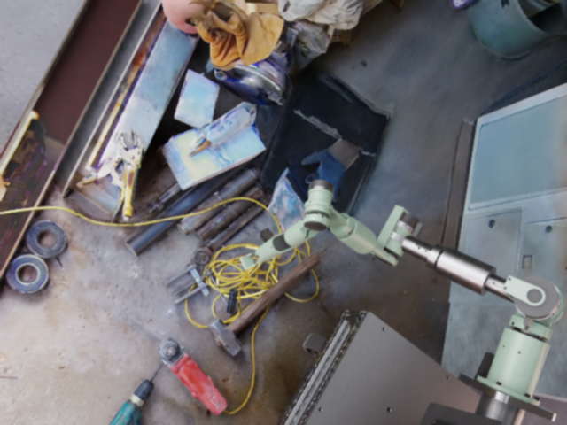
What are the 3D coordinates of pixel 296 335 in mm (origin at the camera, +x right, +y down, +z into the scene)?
(39, 371, 1755)

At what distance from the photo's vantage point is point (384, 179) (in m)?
1.949

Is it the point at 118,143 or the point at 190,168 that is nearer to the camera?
the point at 118,143

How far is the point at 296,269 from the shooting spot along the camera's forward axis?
1.718 meters

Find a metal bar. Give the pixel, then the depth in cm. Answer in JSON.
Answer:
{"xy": [234, 184], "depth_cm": 169.9}

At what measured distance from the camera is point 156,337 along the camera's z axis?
1.601 meters

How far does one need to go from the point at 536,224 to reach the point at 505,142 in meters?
0.348

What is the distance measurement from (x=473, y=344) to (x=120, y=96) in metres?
1.265

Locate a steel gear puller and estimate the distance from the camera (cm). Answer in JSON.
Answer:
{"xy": [195, 276], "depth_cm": 164.2}

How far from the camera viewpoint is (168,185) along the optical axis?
167.1cm

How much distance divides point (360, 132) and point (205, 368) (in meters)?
0.896

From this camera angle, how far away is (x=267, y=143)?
1.757 m

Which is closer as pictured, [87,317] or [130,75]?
[130,75]

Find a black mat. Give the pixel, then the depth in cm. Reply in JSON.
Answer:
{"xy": [296, 139], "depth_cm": 182.7}

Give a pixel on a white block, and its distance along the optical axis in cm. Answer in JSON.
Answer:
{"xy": [230, 151], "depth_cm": 157.6}

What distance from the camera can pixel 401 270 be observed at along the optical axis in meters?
1.927

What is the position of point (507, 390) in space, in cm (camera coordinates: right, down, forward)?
(44.7, 35.7, 116.1)

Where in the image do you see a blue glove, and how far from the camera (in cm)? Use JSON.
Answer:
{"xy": [346, 150], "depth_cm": 188.1}

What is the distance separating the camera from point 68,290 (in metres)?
1.532

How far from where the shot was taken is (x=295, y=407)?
143.9cm

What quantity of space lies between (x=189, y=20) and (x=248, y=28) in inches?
6.49

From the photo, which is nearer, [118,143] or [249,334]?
[118,143]

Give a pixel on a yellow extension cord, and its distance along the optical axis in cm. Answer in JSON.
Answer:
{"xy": [233, 246], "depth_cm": 171.1}
